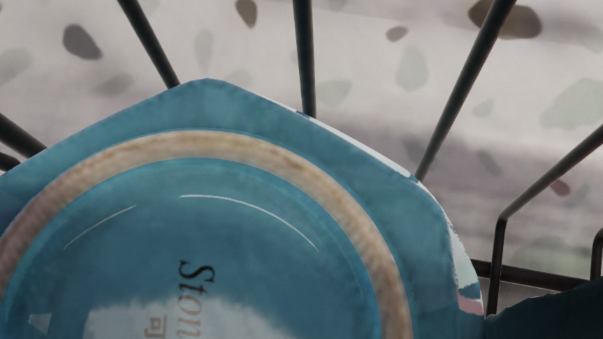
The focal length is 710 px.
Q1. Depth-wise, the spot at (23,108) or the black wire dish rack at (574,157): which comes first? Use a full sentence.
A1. Of the spot at (23,108) and the black wire dish rack at (574,157), the one in front from the camera's view is the black wire dish rack at (574,157).

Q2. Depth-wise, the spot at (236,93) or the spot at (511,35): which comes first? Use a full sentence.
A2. Of the spot at (236,93) and the spot at (511,35), the one in front from the camera's view is the spot at (236,93).

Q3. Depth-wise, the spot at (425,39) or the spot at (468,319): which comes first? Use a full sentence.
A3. Of the spot at (425,39) and the spot at (468,319), the one in front from the camera's view is the spot at (468,319).

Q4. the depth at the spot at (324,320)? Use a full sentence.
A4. Looking through the camera, the spot at (324,320) is about 0.078 meters away.

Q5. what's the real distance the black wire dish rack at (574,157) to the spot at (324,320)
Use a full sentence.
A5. A straight line from the black wire dish rack at (574,157) to the spot at (324,320) would be 0.078 meters long.

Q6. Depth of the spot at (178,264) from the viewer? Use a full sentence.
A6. The z-distance from the camera to the spot at (178,264) is 0.080 meters.

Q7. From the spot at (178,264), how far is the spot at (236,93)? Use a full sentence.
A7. In the real scene, the spot at (178,264) and the spot at (236,93) are separated by 0.021 meters, point to point.

